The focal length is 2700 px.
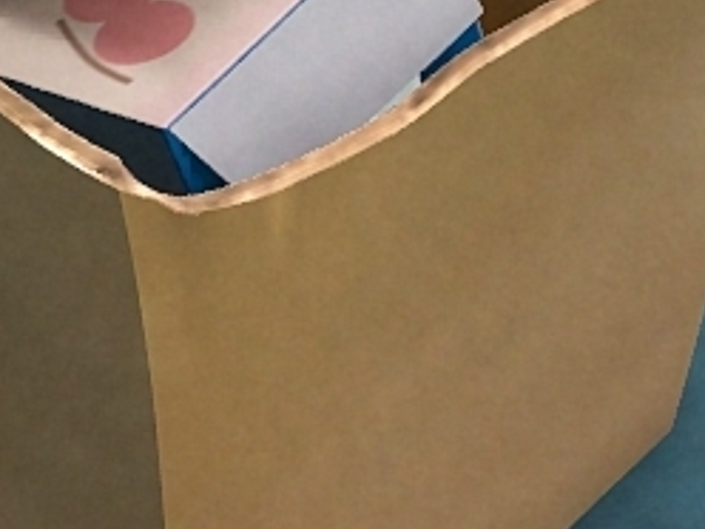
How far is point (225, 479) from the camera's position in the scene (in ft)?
1.163

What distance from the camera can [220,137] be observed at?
0.352 m

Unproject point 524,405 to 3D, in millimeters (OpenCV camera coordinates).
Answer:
(27, 22, 417)

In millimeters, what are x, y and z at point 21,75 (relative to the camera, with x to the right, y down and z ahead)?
(-45, -26, 370)

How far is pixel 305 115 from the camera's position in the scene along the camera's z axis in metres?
0.358

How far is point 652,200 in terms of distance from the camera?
0.404 meters

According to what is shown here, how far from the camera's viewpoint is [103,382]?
13.39 inches

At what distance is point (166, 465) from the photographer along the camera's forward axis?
1.124ft

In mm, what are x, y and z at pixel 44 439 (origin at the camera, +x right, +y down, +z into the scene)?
(-41, 24, 366)

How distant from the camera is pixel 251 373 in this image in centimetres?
34.0

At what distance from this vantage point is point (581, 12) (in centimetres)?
33.2

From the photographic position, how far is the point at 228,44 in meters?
0.357
